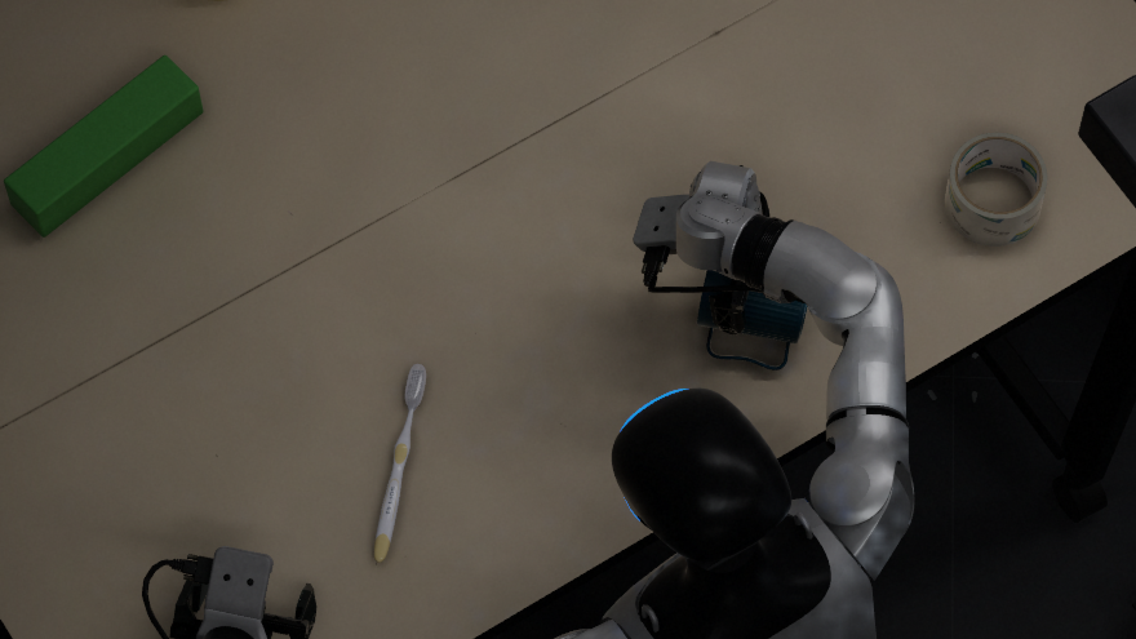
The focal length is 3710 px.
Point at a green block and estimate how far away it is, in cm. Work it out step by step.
Position in the image: (93, 138)
Endpoints: (18, 212), (189, 78)
Span in the image = √((189 - 18)² + (212 - 78)²) = 217 px
Real span ≈ 20.0 cm
Depth = focal length × real span / span in the image = 3710 × 20.0 / 217 = 341.9 cm
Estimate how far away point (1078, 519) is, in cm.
412.6
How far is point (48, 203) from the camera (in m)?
3.363
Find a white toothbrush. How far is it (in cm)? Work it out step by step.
Position in the image: (398, 467)
Endpoints: (380, 562), (419, 364)
Span in the image = √((419 - 380)² + (562 - 364)²) = 202 px
Real span ≈ 18.9 cm
Depth = focal length × real span / span in the image = 3710 × 18.9 / 202 = 347.1 cm
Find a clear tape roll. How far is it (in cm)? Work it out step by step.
Position in the image: (993, 235)
Endpoints: (985, 245), (1006, 133)
Span in the image = √((1006 - 985)² + (245 - 133)²) = 114 px
Real span ≈ 10.4 cm
Depth = focal length × real span / span in the image = 3710 × 10.4 / 114 = 338.5 cm
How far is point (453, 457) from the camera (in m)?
3.319
